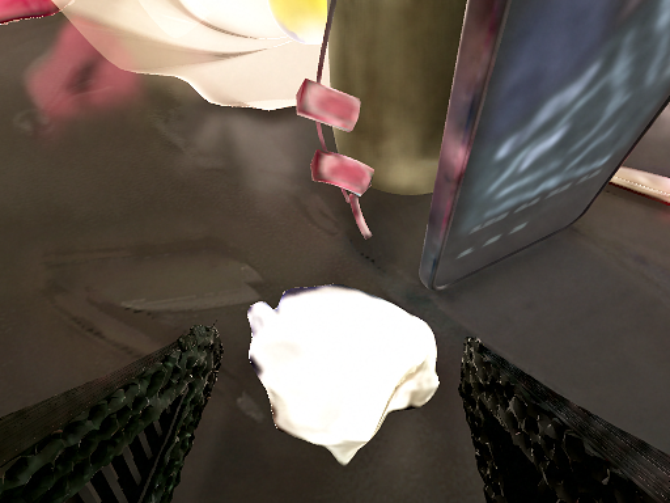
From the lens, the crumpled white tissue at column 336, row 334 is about 0.092 meters away.
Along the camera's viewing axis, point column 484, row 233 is 0.105 meters out.
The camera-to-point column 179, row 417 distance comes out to 0.083 meters.
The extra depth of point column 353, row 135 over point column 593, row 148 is 0.030 meters.
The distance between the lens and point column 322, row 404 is 0.084 meters.
